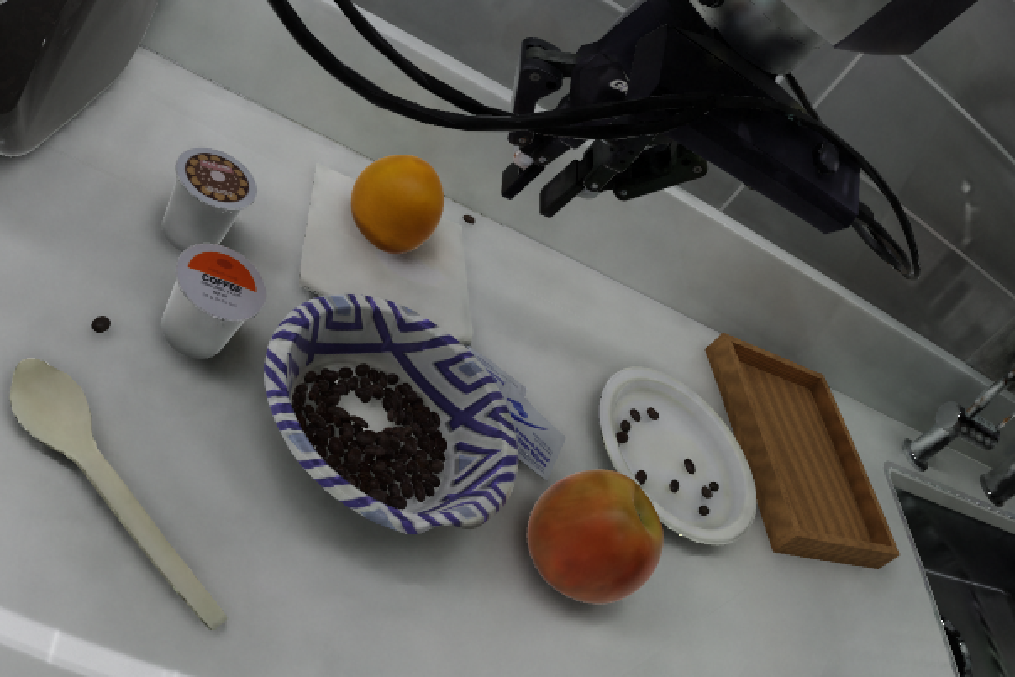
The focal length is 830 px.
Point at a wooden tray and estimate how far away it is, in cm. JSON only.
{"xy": [757, 437], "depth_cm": 63.1}
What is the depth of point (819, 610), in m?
0.545
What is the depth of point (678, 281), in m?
0.726
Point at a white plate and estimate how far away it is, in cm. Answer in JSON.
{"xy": [731, 514], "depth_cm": 56.1}
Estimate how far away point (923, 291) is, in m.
0.768
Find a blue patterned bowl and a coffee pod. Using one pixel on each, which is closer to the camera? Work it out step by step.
Blue patterned bowl: at (468, 461), depth ≈ 45.5 cm
Coffee pod: at (200, 308), depth ≈ 38.2 cm
Depths: 38.2 < 45.5
Closer: coffee pod
